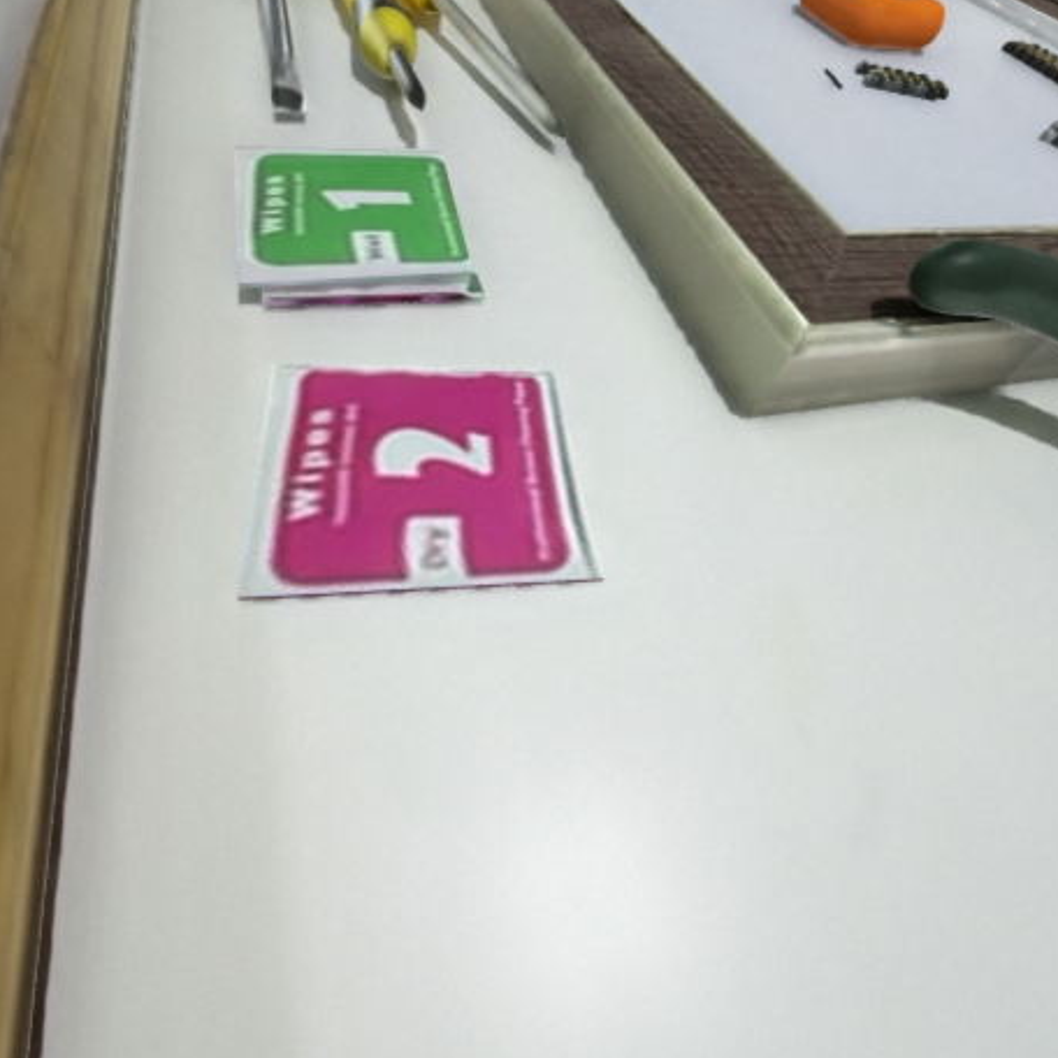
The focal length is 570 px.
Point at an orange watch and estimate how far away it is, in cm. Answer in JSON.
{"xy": [880, 22], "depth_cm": 17.6}
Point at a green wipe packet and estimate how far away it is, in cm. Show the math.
Pixel: (365, 200)
Endpoints: (236, 217), (457, 211)
Size in pixels = √((457 − 236)² + (217 − 211)²) = 221 px
True size ≈ 3.9 cm
Depth = focal length × true size / size in pixels = 570 × 3.9 / 221 = 10.1 cm
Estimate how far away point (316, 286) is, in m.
0.10
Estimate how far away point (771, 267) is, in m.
0.09
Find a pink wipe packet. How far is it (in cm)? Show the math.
Pixel: (360, 523)
Endpoints: (255, 483), (577, 466)
Size in pixels = √((577 − 255)² + (483 − 466)²) = 322 px
True size ≈ 4.3 cm
Depth = focal length × true size / size in pixels = 570 × 4.3 / 322 = 7.6 cm
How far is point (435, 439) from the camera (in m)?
0.08
